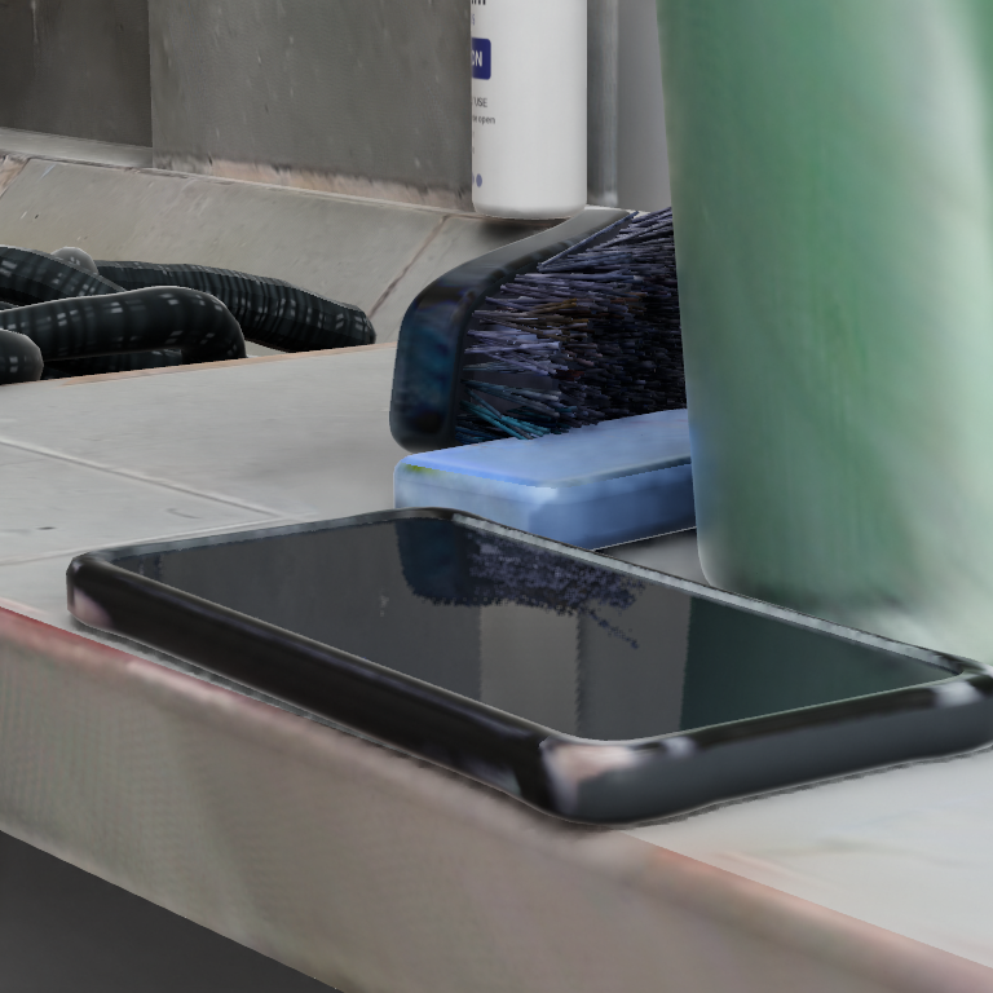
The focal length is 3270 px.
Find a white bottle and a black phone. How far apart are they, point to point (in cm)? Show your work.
White bottle: at (548, 74), depth ≈ 127.7 cm
Black phone: at (444, 594), depth ≈ 60.1 cm
Difference in the image plane ≈ 18.3 cm
Depth difference = 127.7 - 60.1 = 67.6 cm
Straight-line distance = √(difference in the image plane² + depth difference²) = √(18.3² + 67.6²) = 70.0 cm
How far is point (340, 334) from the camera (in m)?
1.254
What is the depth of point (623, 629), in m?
0.575
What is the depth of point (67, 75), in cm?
170.7
